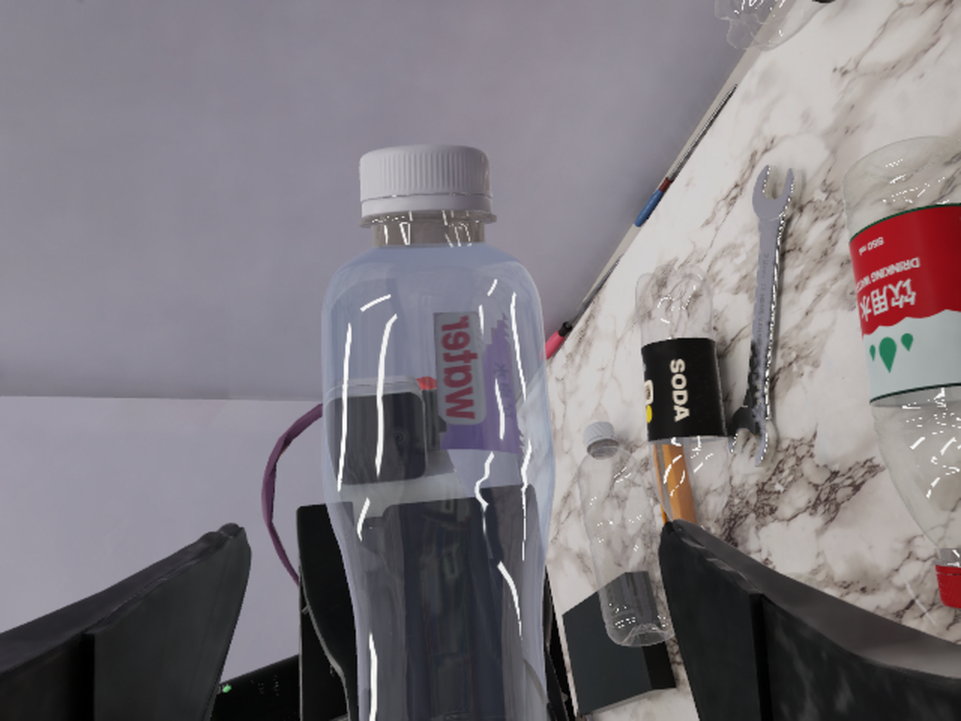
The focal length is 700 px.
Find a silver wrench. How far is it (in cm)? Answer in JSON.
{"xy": [762, 344], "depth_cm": 51.3}
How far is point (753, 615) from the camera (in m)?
0.10
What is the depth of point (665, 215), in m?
0.66
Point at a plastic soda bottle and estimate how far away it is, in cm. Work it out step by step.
Pixel: (671, 367)
Edges: (645, 403), (722, 396)
Size in the image = √((722 − 645)² + (403 − 396)²) = 77 px
Actual size ≈ 5.9 cm
Depth = focal length × actual size / size in the image = 700 × 5.9 / 77 = 53.6 cm
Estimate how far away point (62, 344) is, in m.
0.84
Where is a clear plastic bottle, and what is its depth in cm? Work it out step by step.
Pixel: (455, 555)
Edges: (321, 457), (555, 457)
Size in the image = 555 − 321 = 234 px
Actual size ≈ 5.5 cm
Depth = focal length × actual size / size in the image = 700 × 5.5 / 234 = 16.5 cm
